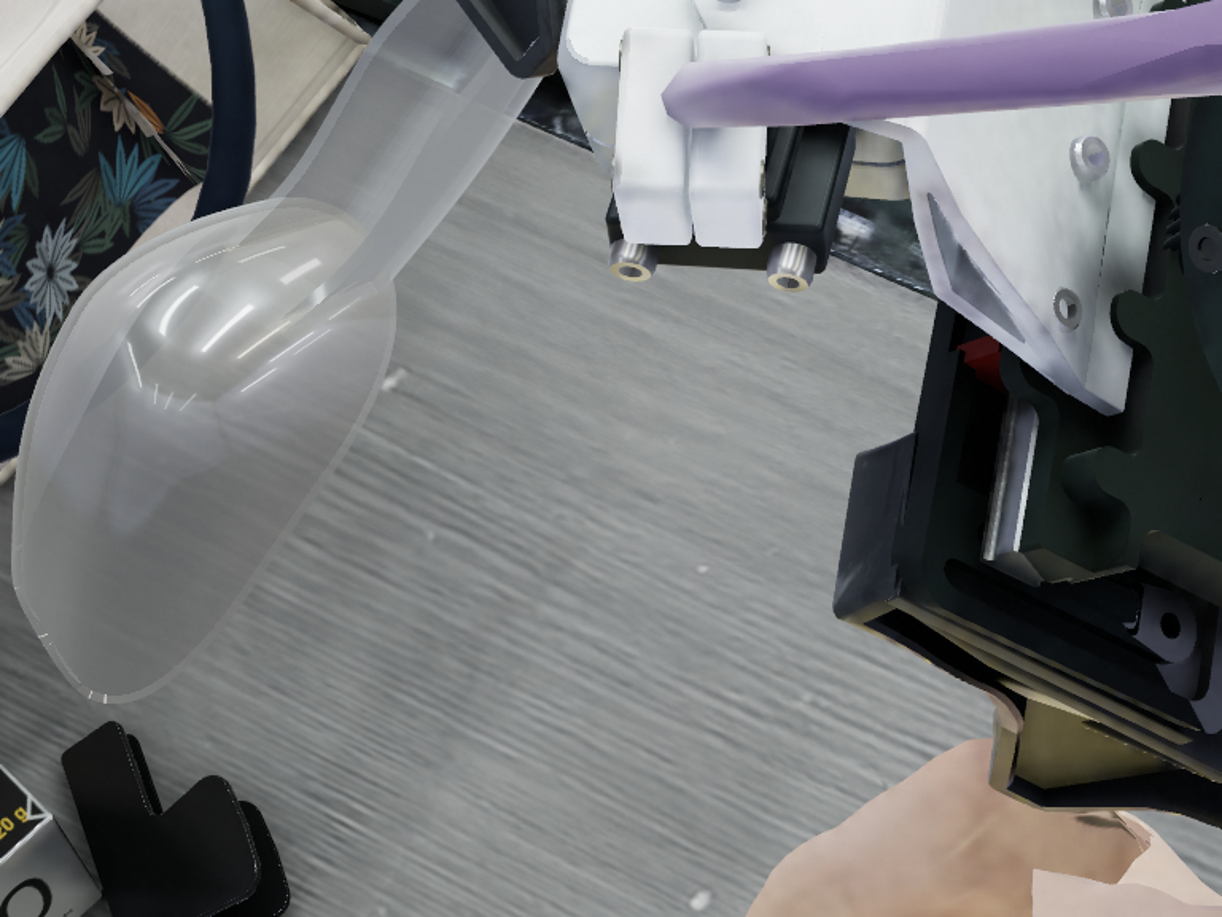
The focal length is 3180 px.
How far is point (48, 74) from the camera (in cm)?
86.4
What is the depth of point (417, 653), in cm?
86.0
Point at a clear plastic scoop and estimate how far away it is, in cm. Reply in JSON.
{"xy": [183, 464], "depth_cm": 58.4}
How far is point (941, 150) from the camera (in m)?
0.337
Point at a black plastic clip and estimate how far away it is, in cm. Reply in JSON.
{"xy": [215, 865], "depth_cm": 81.2}
